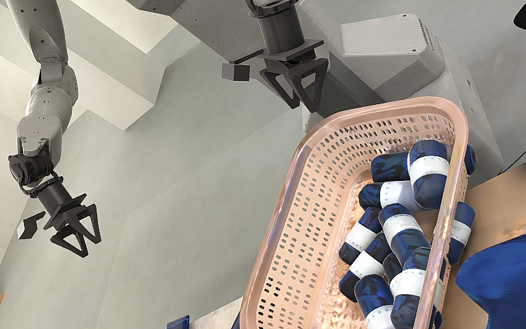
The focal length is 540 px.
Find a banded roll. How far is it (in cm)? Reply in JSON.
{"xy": [405, 236], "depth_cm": 66.5}
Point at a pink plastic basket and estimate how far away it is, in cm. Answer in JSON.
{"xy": [331, 315], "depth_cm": 76.5}
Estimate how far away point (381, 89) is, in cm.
163.3
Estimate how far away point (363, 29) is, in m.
1.670
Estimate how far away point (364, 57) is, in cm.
159.0
